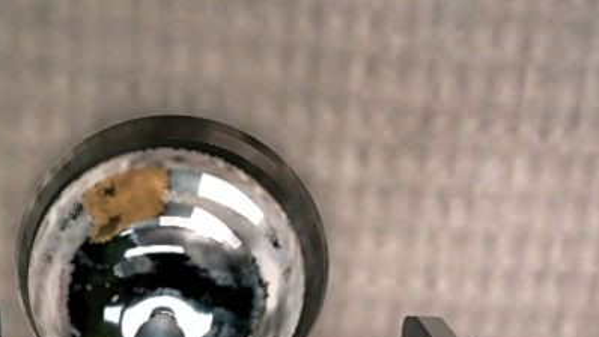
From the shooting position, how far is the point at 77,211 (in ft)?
0.50

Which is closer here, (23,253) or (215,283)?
(215,283)

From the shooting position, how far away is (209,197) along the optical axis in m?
0.15

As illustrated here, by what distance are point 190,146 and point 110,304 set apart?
0.145 ft

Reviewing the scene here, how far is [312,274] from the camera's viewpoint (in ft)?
0.58

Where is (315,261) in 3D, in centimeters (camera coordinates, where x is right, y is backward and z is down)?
(0.4, -17.8, 2.4)

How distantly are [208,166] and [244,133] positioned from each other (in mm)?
19

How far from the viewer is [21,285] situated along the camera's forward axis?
17.0 cm

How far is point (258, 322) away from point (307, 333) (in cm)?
3.5

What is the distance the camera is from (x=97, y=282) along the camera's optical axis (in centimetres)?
14.2

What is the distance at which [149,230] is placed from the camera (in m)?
0.14

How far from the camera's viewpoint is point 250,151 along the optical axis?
0.563 feet

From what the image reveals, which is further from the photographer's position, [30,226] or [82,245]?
[30,226]

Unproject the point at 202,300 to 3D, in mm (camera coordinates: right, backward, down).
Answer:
(-21, -144, 28)

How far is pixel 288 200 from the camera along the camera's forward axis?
0.17 metres

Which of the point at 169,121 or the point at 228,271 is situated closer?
the point at 228,271

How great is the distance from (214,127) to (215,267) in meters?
0.04
